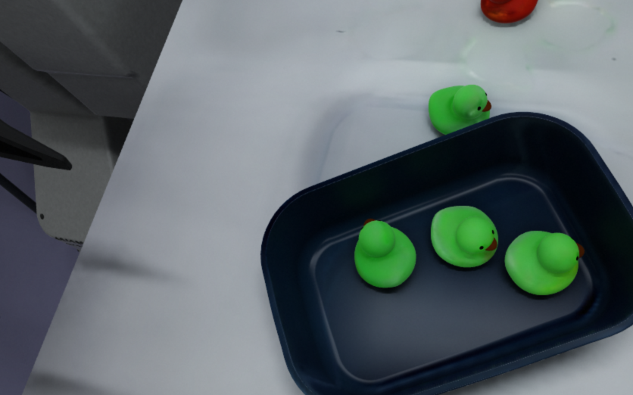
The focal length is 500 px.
How far away from the viewer does the green rubber duck located at (391, 253) sit in mm?
382
distance from the green rubber duck located at (391, 253) to point (421, 115) in mm?
144
Give an estimate of the distance between point (266, 292) and point (456, 314). Give it in mm.
157
